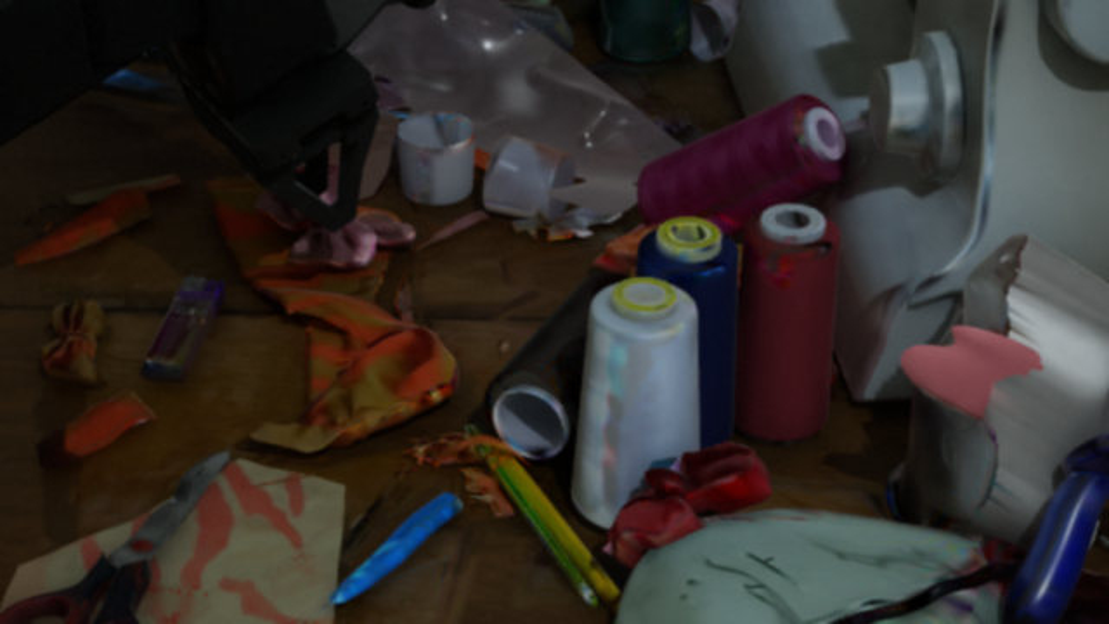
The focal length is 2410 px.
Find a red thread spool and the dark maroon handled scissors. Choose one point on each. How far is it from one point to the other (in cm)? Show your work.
Red thread spool: pixel (775, 340), depth ≈ 111.6 cm
Dark maroon handled scissors: pixel (125, 574), depth ≈ 104.1 cm
Difference across the image ≈ 30.4 cm
Depth difference = 111.6 - 104.1 = 7.5 cm
Total distance = sqrt(difference across the image^2 + depth difference^2) = sqrt(30.4^2 + 7.5^2) = 31.3 cm
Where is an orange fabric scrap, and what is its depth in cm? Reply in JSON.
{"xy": [132, 198], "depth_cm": 132.3}
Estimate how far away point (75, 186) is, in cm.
135.2
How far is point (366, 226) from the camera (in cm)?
127.4
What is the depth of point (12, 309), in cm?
124.4
